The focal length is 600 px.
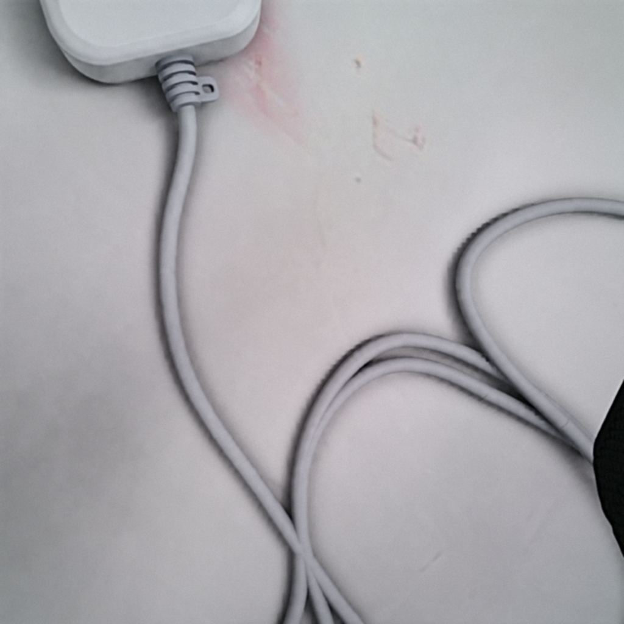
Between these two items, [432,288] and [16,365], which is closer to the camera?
[16,365]

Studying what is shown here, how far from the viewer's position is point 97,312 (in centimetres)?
22.5

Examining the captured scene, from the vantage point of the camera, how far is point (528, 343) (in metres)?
0.250

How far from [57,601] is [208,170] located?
172 mm

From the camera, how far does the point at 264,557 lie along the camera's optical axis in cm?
23.8

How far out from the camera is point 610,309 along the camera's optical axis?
0.255 m

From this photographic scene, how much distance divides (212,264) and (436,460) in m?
0.120

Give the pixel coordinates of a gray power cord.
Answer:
[346,375]

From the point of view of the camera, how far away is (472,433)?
0.814 feet

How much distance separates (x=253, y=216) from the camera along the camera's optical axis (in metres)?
0.232

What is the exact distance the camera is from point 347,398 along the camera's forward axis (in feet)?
0.772

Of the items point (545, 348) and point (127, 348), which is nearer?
point (127, 348)

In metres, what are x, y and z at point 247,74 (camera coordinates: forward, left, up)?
(0.230, 0.025, 0.090)

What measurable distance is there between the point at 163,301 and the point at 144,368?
0.027 meters

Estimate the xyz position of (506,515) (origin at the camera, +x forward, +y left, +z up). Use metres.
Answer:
(0.252, -0.081, -0.085)

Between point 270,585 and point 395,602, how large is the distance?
0.170 feet

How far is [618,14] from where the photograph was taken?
0.250 m
